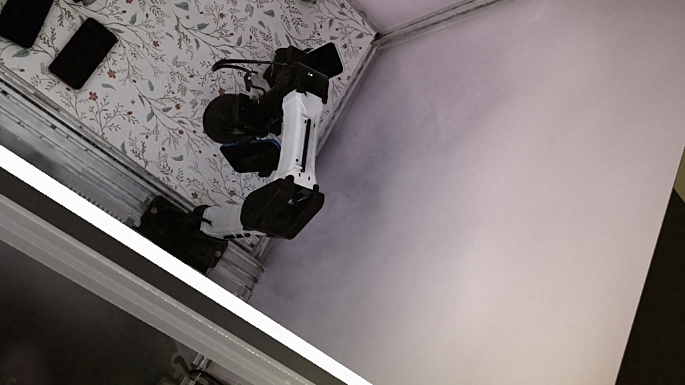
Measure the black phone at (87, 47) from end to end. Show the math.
Actual size ≈ 14.8 cm
Opposite edges: (61, 81), (104, 26)
Size in pixels = √((104 - 61)² + (81 - 26)²) = 70 px
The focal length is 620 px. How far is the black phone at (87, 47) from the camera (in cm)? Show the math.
Distance = focal length × actual size / size in pixels = 620 × 14.8 / 70 = 131.1 cm
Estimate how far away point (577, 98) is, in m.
1.057
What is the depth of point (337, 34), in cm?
165.5
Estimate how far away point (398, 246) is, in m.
1.169
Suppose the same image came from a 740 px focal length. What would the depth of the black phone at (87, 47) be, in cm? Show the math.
Distance = focal length × actual size / size in pixels = 740 × 14.8 / 70 = 156.5 cm
